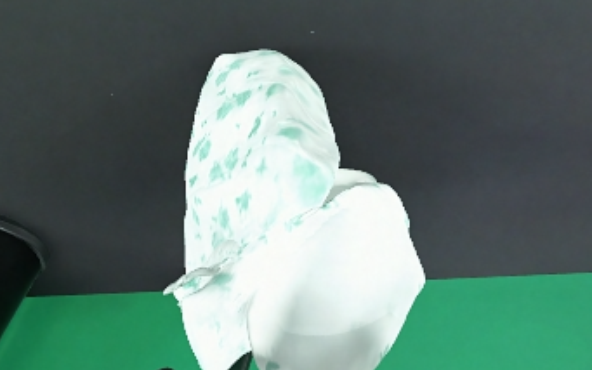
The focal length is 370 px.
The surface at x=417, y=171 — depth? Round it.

Looks like 0.37 metres.

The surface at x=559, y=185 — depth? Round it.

Looks like 0.38 metres.

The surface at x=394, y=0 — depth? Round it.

Looks like 0.26 metres.

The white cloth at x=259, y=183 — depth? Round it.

Looks like 0.16 metres.

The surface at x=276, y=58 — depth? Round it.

Looks like 0.22 metres.

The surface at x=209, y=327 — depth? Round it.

Looks like 0.17 metres.

